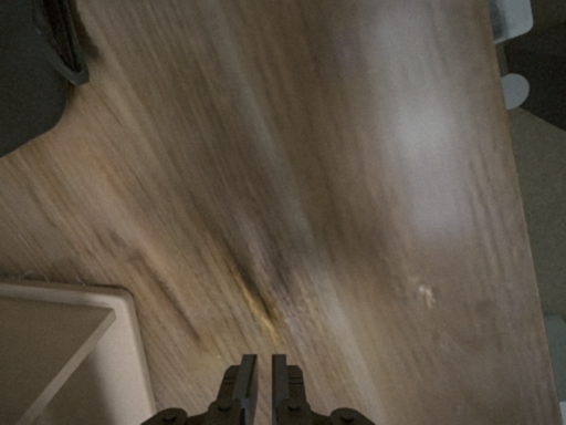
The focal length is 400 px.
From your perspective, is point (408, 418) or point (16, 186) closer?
point (16, 186)

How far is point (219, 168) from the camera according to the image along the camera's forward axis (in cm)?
20.0

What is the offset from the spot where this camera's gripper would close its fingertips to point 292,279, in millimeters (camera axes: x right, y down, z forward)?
(14, -39, 41)

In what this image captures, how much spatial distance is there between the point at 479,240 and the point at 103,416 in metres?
0.282

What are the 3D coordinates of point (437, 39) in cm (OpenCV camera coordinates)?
(6.2, -7.0, 15.9)

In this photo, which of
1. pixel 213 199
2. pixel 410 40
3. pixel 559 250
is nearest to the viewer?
pixel 410 40

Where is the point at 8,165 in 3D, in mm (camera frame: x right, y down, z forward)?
(-154, -26, 221)

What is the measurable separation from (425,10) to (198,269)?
0.560 feet

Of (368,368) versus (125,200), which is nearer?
(125,200)

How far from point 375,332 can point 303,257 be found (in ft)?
0.206

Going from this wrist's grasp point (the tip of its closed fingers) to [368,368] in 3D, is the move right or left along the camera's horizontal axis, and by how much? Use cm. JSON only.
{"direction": "right", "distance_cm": 6.0}

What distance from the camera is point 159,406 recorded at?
290 millimetres

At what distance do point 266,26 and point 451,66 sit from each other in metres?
0.079

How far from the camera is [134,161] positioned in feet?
0.677

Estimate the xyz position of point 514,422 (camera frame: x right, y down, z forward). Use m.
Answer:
(0.139, 0.126, 0.238)

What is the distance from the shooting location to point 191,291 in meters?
0.238

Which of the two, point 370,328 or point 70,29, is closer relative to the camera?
point 70,29

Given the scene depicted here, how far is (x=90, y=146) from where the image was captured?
207 millimetres

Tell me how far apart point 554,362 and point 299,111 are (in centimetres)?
119.0

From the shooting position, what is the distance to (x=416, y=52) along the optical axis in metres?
0.163

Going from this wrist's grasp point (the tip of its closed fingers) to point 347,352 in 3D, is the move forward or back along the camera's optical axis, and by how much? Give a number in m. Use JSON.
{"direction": "forward", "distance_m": 0.057}

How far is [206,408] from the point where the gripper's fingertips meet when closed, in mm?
128

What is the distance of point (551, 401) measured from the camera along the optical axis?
227 millimetres

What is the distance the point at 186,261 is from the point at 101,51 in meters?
0.116

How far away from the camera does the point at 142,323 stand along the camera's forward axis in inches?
10.10

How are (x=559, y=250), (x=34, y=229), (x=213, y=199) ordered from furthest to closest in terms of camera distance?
(x=559, y=250) > (x=34, y=229) > (x=213, y=199)

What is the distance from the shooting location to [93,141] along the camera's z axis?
20.6 cm
